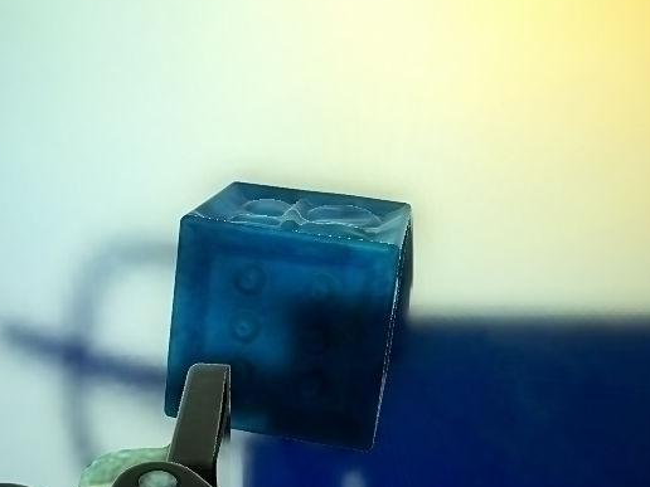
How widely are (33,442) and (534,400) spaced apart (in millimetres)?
167

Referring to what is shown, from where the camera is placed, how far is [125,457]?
127 millimetres

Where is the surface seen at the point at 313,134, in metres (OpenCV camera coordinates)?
(-0.004, -0.032, 0.264)

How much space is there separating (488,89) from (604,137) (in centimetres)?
3.4

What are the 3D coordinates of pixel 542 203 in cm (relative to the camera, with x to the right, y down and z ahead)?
(6.1, -1.1, 26.0)

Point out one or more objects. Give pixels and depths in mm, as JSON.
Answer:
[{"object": "blue block", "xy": [299, 360], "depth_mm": 227}]

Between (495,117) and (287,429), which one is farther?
(495,117)

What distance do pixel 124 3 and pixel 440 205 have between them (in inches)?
4.34

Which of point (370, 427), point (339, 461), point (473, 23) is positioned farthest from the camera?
point (339, 461)

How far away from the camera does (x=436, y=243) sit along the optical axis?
267mm

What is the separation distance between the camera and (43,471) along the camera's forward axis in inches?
12.01

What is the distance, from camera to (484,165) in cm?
25.9

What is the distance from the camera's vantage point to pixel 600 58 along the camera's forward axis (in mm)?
249

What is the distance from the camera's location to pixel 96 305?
0.29 metres

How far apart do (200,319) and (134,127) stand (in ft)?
0.25

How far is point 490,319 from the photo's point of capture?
0.885ft

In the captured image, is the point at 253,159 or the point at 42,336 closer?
the point at 253,159

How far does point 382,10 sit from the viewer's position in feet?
0.83
